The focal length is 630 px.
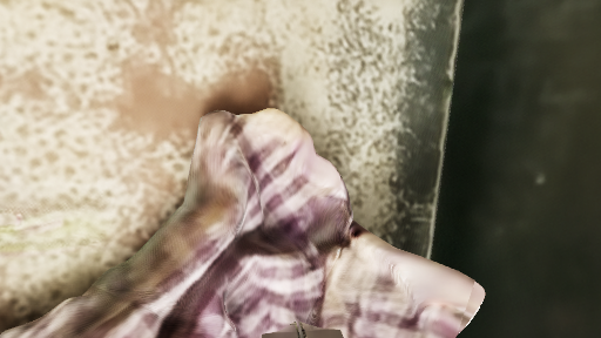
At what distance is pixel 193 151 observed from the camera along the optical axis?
26.9cm

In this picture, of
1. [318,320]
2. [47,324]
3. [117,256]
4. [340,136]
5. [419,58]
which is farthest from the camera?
[419,58]

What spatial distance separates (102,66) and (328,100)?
0.344 feet

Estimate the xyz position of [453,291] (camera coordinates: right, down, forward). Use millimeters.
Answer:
(65, 52, 267)

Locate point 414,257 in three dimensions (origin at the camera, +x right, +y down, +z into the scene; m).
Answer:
(0.050, 0.039, 0.275)

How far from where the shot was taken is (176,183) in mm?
266

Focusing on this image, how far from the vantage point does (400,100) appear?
0.321 m

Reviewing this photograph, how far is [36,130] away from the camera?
0.239m

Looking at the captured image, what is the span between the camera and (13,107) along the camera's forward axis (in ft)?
0.770

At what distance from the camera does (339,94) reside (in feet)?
0.996

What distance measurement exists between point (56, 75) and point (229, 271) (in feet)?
0.332

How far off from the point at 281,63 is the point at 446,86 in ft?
0.325

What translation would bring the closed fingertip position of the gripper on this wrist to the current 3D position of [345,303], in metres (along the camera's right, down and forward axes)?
(0.021, 0.002, 0.048)

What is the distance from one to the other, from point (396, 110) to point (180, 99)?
113mm

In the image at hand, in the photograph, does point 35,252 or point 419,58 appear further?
point 419,58

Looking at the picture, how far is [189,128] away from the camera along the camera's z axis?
268 millimetres

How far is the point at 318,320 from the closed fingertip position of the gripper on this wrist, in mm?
52

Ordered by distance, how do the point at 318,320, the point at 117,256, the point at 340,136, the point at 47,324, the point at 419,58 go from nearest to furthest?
1. the point at 47,324
2. the point at 117,256
3. the point at 318,320
4. the point at 340,136
5. the point at 419,58

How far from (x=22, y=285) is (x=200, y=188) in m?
0.077

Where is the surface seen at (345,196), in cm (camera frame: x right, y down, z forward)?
(2.0, 1.2, 28.1)

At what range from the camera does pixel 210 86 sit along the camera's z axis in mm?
272

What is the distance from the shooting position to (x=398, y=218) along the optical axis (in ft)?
1.060

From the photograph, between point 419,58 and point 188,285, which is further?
point 419,58

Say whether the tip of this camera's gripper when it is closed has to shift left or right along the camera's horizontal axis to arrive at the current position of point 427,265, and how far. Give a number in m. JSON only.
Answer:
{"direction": "right", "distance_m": 0.056}

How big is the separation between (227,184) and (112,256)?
0.178 feet

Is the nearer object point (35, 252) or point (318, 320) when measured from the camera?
point (35, 252)
